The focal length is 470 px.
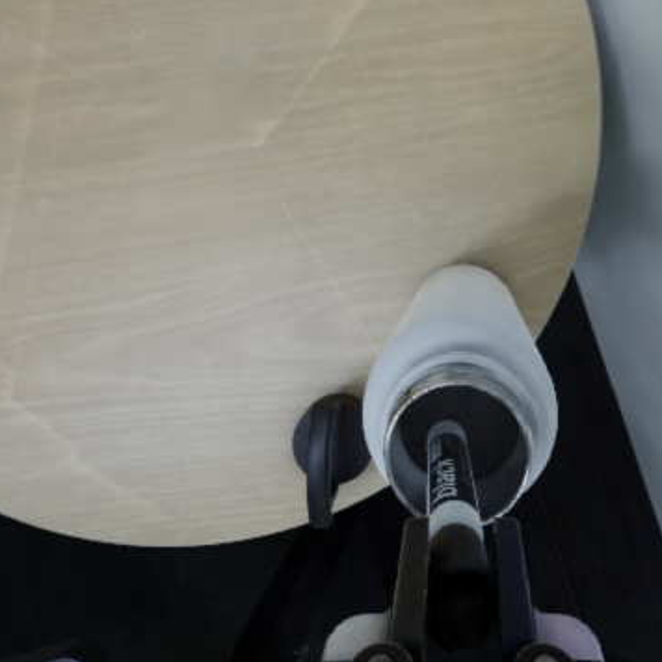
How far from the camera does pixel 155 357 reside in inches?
19.29

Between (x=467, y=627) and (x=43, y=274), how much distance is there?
1.586 ft

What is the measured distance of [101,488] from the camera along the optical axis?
531mm

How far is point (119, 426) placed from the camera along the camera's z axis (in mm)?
513

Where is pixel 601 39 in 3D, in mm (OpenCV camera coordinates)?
(269, -289, 354)

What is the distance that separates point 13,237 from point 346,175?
0.300 metres

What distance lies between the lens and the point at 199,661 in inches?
56.34

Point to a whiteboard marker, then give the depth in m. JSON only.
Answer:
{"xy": [454, 484], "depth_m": 0.168}

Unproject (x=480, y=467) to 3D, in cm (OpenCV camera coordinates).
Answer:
(8.4, 6.4, 25.7)

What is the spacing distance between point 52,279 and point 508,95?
17.13 inches

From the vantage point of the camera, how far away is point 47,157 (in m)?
0.473

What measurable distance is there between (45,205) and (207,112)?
165 mm

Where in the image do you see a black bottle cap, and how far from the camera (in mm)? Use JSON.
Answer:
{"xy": [333, 452], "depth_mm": 439}

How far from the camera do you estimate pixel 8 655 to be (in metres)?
1.554

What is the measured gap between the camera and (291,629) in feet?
2.784

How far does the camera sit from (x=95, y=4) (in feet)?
1.399
